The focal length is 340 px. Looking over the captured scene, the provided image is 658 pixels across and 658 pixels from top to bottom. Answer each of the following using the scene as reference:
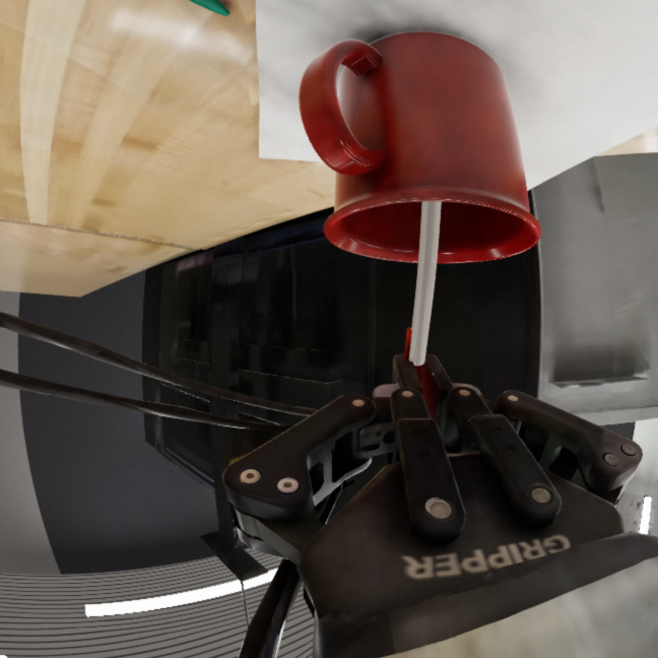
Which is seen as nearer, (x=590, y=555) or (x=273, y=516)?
(x=590, y=555)

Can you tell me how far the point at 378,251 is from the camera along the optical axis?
0.164m

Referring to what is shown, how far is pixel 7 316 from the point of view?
7.0 cm

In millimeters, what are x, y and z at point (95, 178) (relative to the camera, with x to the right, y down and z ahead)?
(-201, -128, 220)

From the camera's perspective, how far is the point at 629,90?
84mm

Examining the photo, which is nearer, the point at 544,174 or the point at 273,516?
the point at 273,516

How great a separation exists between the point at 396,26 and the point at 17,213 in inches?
17.18

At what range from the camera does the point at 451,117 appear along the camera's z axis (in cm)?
8.8

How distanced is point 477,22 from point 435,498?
0.520 ft

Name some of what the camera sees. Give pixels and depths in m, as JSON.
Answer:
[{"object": "dark red mug", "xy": [429, 122], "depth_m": 0.089}]

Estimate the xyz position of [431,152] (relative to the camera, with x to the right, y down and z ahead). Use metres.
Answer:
(0.031, -0.053, 0.089)

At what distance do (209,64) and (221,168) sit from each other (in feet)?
0.383

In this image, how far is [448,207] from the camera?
160 mm

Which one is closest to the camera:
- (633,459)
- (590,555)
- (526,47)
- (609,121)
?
(590,555)

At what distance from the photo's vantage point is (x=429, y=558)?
5.5 centimetres

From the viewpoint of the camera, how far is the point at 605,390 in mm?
788

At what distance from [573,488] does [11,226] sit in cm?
58.6

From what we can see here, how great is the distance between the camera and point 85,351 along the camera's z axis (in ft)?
0.311
